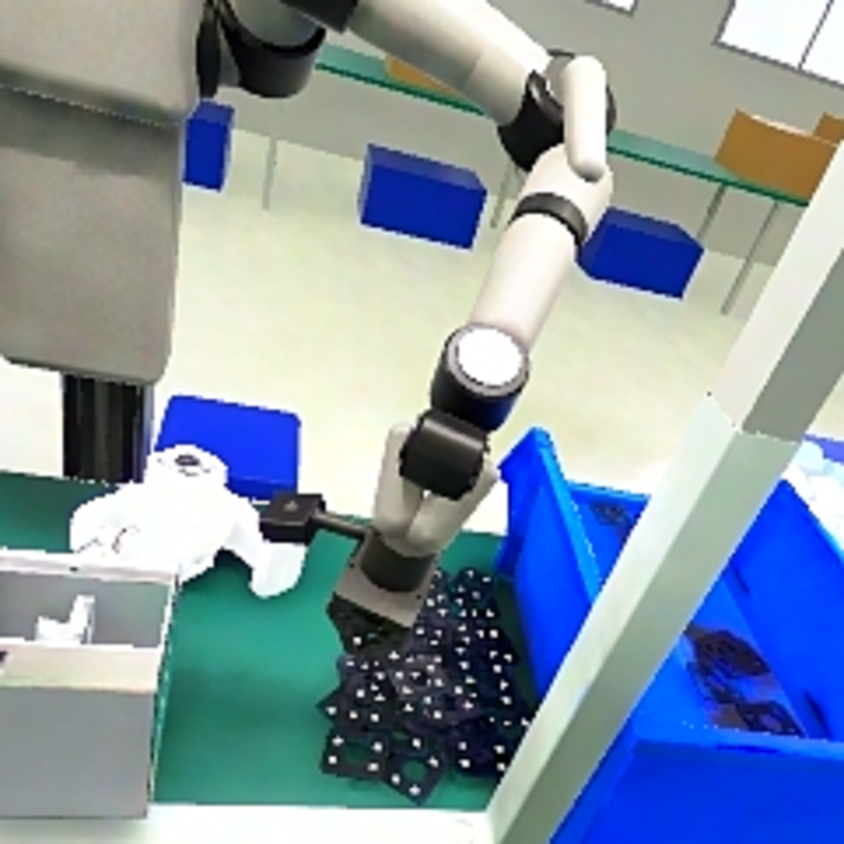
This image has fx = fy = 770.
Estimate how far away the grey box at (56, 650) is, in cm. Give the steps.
Physical span: about 19.1 cm
Opposite edges: (41, 819), (65, 553)
Span in pixels = sqrt((65 - 41)^2 + (819 - 553)^2) = 267 px
Depth = focal length * physical span / span in pixels = 770 * 19.1 / 267 = 55.1 cm
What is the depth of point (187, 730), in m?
0.654
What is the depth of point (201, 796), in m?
0.611
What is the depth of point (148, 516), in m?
0.729
